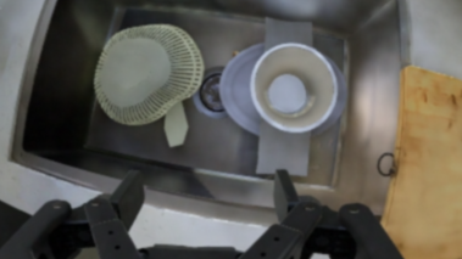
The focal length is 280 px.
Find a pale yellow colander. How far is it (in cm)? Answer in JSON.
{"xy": [139, 68], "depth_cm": 46.1}
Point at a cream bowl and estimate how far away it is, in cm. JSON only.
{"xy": [302, 79], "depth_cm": 51.5}
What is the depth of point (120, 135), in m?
0.574
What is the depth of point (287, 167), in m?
0.504
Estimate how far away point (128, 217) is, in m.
0.130
